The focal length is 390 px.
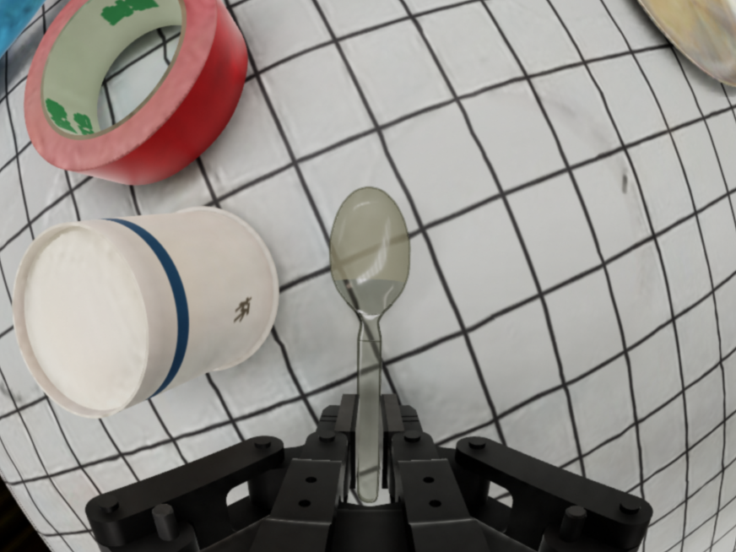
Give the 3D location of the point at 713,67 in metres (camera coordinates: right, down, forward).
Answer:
(0.215, -0.130, 0.150)

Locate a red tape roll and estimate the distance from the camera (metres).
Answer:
(91,40), 0.129 metres

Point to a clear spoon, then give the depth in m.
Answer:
[382, 270], 0.145 m

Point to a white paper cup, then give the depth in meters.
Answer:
[186,303], 0.095 meters

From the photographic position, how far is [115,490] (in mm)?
68

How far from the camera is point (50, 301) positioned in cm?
8.1

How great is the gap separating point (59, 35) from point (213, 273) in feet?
0.45

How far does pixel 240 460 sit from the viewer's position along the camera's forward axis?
91 mm

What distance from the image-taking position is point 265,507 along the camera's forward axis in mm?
96

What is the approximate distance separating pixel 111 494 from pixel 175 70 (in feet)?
0.43

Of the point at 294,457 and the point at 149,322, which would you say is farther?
the point at 294,457

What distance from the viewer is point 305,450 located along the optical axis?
99 mm

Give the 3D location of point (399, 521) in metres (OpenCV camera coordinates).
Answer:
(0.007, 0.051, 0.070)

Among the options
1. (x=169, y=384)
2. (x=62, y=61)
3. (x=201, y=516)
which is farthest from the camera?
(x=62, y=61)

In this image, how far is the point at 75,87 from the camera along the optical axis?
13.4cm

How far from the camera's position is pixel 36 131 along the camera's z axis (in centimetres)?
11.3

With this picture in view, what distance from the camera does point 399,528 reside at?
67 mm

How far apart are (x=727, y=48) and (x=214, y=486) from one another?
351 millimetres

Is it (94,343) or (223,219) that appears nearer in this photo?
(94,343)

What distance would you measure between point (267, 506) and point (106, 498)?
4.8 cm
